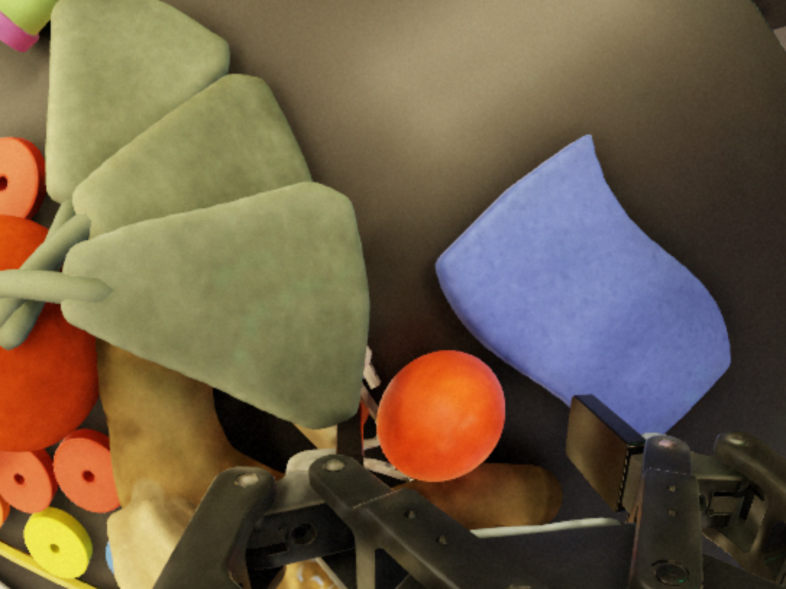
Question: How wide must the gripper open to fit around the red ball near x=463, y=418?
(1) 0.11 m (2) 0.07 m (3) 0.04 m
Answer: (3)

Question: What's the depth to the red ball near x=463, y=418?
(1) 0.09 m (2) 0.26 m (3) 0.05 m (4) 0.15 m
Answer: (4)

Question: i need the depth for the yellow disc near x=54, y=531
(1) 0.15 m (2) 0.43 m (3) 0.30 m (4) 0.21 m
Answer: (4)

